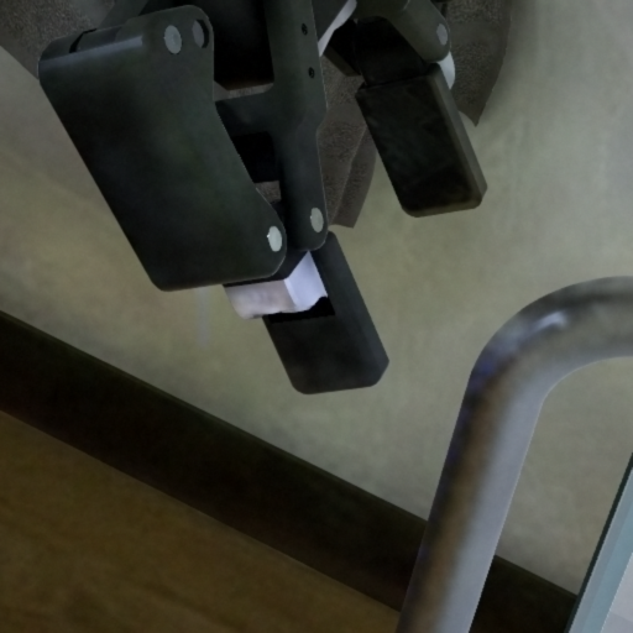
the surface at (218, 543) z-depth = 6.4 feet
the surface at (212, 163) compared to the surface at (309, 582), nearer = the surface at (212, 163)
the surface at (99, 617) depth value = 6.1 feet
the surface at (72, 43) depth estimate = 1.4 feet
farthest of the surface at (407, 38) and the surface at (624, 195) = the surface at (624, 195)
